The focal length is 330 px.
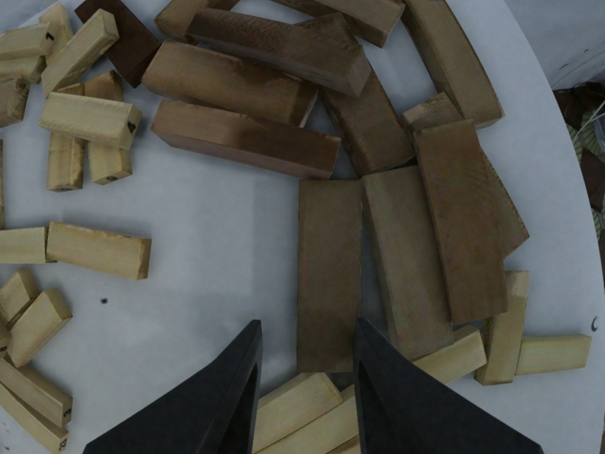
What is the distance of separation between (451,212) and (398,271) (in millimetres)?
28

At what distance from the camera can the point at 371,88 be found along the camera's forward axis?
0.385 ft

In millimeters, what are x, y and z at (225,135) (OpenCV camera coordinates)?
(-26, -31, 106)

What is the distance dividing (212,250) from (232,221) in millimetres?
14

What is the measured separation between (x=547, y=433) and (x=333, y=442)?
12.6 cm

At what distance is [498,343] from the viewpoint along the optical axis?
4.52 inches

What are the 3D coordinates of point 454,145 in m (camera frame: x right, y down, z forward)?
(0.052, -0.028, 0.102)

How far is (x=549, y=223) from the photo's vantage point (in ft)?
0.418

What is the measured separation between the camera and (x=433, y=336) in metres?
0.112

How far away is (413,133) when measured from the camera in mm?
105

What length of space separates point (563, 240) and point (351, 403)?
12.6cm

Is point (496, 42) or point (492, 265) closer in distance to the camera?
point (492, 265)

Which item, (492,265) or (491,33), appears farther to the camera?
(491,33)

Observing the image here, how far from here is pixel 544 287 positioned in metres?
0.126

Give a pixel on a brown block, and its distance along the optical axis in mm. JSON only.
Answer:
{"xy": [340, 217], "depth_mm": 115}

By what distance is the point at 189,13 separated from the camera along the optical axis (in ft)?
0.392

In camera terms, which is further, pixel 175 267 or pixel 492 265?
pixel 175 267

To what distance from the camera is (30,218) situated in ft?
0.413
